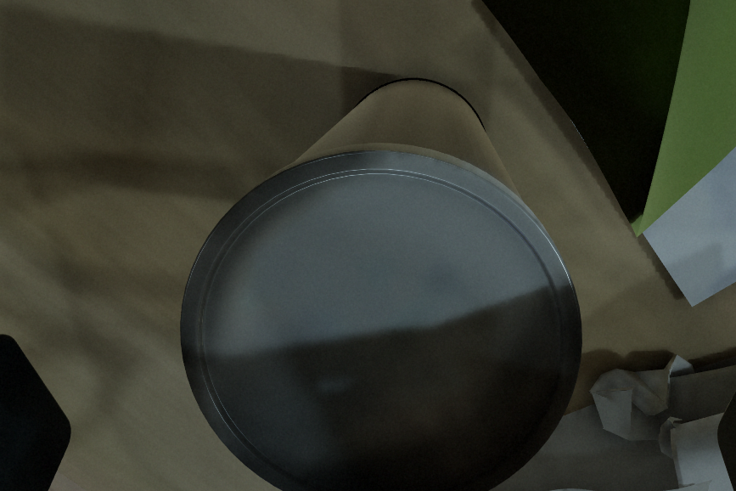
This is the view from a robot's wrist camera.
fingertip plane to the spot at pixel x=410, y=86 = 13.0 centimeters
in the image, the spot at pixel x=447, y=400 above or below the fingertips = below
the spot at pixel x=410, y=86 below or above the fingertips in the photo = above
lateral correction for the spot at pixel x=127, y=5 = left
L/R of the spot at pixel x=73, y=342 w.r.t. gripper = left
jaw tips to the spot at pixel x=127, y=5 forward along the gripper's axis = 17.3 centimeters
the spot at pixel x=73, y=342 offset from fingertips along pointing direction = 12.0 centimeters
